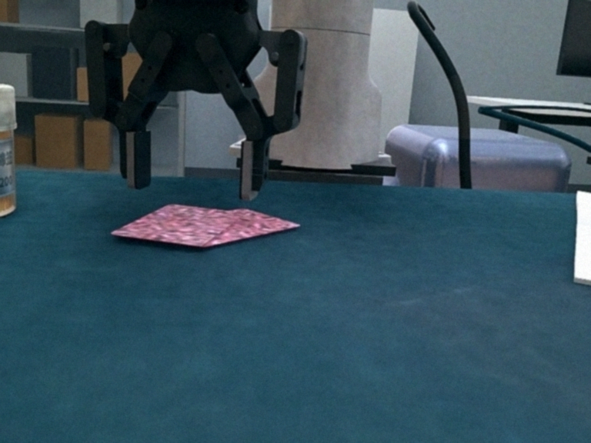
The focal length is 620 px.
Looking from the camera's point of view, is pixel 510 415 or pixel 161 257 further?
pixel 161 257

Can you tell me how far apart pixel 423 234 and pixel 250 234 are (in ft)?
0.403

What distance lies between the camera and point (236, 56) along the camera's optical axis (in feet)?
1.209

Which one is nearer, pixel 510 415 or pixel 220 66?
pixel 510 415

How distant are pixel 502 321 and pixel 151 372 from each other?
0.161 m

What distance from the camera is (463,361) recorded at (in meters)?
0.242

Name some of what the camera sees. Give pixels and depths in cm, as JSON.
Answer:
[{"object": "playing card", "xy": [170, 225], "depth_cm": 38.6}]

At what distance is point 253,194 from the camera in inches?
15.62

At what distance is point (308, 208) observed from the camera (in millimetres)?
478

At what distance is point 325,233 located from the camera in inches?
16.21

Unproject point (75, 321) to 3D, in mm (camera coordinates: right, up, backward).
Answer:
(-90, -41, -252)

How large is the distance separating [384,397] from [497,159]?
0.635m

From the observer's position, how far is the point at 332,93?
639 millimetres

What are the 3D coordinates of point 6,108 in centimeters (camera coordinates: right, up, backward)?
(-17.8, 7.0, -38.0)

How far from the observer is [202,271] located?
0.321 m

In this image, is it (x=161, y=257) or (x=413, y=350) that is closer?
(x=413, y=350)

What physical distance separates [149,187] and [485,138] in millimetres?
489

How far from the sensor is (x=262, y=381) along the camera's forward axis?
21.6 cm
